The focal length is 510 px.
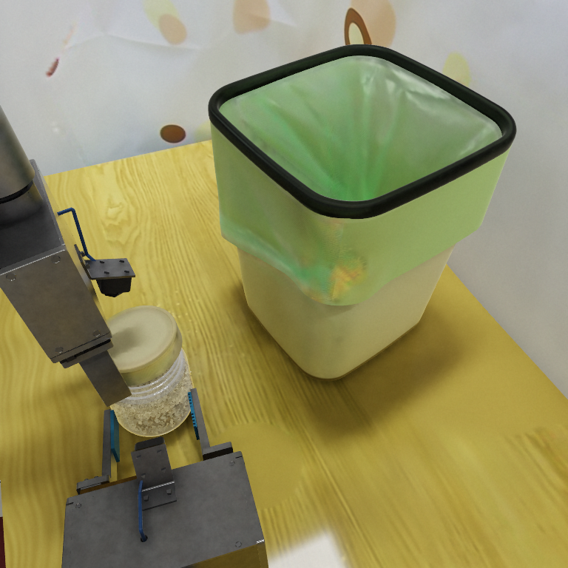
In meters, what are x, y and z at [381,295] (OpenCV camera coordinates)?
(0.092, 0.011, 0.485)

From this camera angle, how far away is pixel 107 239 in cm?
73.9

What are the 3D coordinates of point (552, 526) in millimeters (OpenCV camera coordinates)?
(247, 223, 473)

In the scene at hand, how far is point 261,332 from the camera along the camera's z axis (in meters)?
0.63

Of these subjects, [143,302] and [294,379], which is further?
[143,302]

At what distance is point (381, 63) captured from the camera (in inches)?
21.23

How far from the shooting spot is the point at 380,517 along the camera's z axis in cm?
47.8

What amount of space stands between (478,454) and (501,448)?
0.03 m

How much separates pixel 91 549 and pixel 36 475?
16.4 cm

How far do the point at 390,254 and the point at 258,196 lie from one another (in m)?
0.12

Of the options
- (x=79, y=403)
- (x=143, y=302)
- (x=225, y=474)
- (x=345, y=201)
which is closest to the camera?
(x=345, y=201)

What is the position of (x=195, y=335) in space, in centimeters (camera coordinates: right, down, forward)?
(-10.7, 6.2, 62.3)

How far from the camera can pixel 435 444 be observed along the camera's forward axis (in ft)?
1.73

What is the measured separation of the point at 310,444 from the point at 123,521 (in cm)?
20.2

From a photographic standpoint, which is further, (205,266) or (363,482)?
(205,266)

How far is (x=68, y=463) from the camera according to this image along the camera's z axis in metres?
0.51

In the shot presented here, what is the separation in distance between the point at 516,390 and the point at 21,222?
20.29 inches

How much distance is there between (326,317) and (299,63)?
10.10 inches

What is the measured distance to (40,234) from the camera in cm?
33.0

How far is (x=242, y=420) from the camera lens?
546 millimetres

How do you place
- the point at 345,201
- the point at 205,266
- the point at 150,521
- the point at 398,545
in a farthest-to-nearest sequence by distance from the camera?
the point at 205,266, the point at 398,545, the point at 150,521, the point at 345,201

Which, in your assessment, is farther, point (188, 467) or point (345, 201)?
point (188, 467)

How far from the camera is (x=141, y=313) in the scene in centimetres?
49.6
